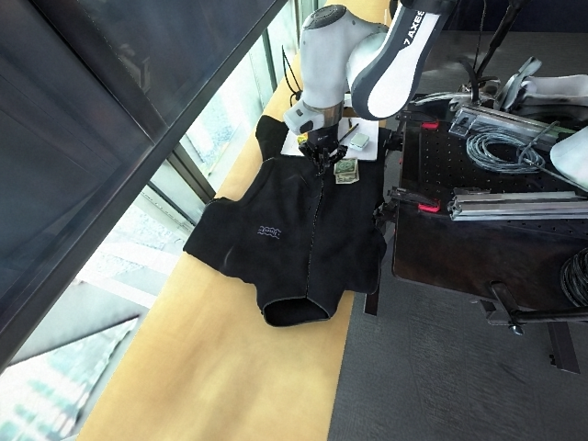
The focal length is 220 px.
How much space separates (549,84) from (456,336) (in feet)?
3.328

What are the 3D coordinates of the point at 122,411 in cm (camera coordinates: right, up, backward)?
(-34.7, -38.6, -43.5)

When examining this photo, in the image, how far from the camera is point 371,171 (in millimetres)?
628

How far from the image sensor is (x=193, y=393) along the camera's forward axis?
0.437m

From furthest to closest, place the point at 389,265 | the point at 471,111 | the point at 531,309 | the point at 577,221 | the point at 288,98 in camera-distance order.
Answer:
the point at 389,265, the point at 288,98, the point at 471,111, the point at 577,221, the point at 531,309

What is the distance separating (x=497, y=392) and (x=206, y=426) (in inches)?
46.63

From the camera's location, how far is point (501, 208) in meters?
0.406

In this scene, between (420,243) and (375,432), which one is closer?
(420,243)

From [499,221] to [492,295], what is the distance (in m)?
0.153

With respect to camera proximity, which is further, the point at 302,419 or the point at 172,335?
the point at 172,335

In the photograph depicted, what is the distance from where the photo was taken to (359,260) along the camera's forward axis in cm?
50.0

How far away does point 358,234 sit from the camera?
0.542 meters

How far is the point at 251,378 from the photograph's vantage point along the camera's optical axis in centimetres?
43.9

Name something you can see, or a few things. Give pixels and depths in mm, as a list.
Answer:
- folded banknote [344,169]: 634 mm
- coiled grey cable [496,163]: 477 mm
- black jacket [301,258]: 512 mm

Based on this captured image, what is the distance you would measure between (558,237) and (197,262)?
0.790 m

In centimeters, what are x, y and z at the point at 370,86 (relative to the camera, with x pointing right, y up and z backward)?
(11.5, 20.0, -32.2)

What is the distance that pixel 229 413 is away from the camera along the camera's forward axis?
415 mm

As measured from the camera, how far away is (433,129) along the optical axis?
1.884 ft
